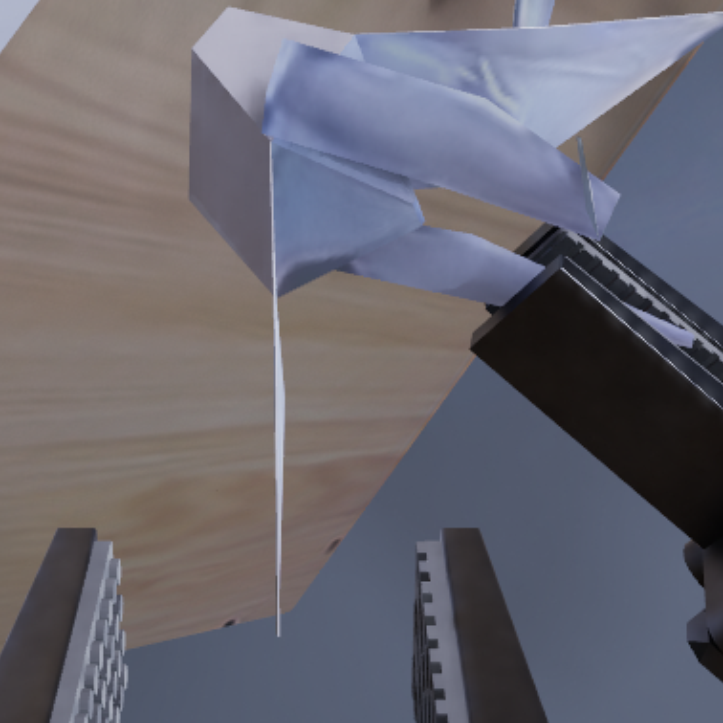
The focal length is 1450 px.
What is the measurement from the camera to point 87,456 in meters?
0.595

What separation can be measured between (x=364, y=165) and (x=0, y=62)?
209 mm

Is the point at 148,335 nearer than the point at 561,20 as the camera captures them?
Yes

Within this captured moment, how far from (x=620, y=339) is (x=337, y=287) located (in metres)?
0.407

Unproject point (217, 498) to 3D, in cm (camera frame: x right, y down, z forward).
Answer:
(-7.0, 6.6, 70.6)

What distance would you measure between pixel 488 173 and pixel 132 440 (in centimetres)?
40.1

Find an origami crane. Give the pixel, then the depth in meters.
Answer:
(406, 108), 0.236 meters

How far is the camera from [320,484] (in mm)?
784

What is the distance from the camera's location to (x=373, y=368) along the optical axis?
2.406 ft

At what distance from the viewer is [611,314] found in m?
0.246

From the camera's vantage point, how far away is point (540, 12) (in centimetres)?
52.6

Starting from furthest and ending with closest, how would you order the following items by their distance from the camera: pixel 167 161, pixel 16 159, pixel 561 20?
1. pixel 561 20
2. pixel 167 161
3. pixel 16 159

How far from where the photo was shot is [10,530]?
1.941 feet

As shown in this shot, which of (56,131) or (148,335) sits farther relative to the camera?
(148,335)

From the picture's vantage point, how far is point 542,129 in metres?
0.276

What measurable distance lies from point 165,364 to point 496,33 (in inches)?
14.09

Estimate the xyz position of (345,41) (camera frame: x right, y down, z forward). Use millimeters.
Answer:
(-3, -57, 258)

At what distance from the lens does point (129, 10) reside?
0.438 metres
